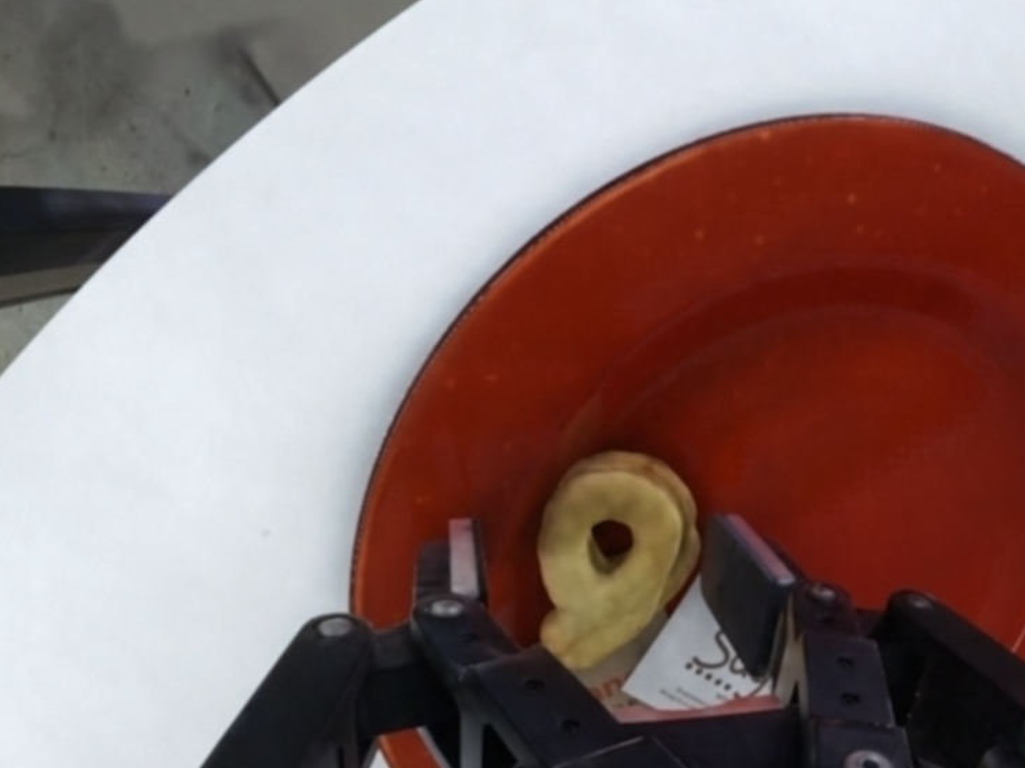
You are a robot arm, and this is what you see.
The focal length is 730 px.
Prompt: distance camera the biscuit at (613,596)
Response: about 6.7in

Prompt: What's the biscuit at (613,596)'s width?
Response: about 1.7in

